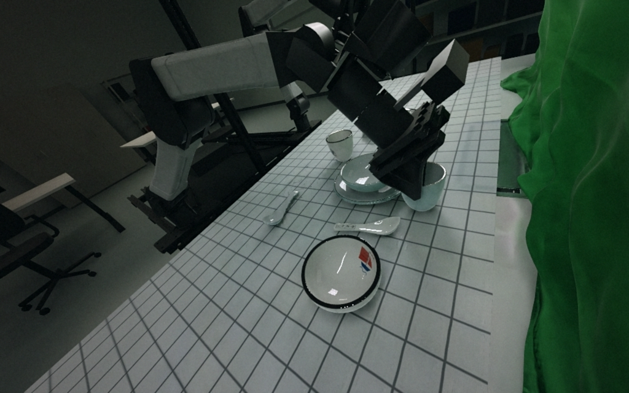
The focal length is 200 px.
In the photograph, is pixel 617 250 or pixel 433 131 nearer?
pixel 617 250

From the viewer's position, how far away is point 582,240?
163 millimetres

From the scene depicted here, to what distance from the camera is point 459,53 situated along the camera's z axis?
20.9 centimetres

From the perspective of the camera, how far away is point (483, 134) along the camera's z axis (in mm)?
492

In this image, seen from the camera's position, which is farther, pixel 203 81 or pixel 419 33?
pixel 203 81

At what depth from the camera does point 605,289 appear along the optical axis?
0.136 metres

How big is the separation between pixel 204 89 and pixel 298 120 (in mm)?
609

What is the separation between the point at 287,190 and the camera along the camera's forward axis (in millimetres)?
586

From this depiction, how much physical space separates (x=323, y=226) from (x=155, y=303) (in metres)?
0.378

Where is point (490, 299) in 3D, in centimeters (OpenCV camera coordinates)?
(21.2, 12.4, 24.7)

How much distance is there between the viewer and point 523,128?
0.430 m

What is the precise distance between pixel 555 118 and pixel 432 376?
0.424m

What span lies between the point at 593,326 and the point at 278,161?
2.862ft

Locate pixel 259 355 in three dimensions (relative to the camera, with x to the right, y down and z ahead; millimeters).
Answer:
(-76, 218, 281)

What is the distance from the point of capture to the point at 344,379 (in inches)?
9.18

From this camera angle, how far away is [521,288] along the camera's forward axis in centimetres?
24.5

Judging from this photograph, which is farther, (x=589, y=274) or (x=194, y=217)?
(x=194, y=217)
